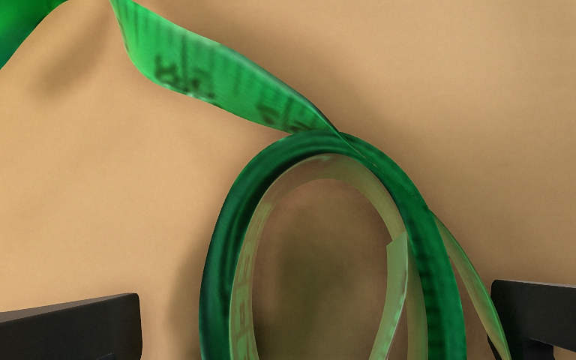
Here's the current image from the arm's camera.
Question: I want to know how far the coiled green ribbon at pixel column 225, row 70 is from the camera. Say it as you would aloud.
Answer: Ninety-one millimetres.

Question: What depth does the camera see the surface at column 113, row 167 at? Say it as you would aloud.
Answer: One hundred twenty-four millimetres.

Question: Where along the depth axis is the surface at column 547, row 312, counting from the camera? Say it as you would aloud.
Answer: Seventy-seven millimetres.

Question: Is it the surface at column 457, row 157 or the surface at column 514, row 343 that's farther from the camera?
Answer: The surface at column 457, row 157.

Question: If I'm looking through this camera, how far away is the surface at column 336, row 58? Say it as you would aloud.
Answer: One hundred thirty-five millimetres.

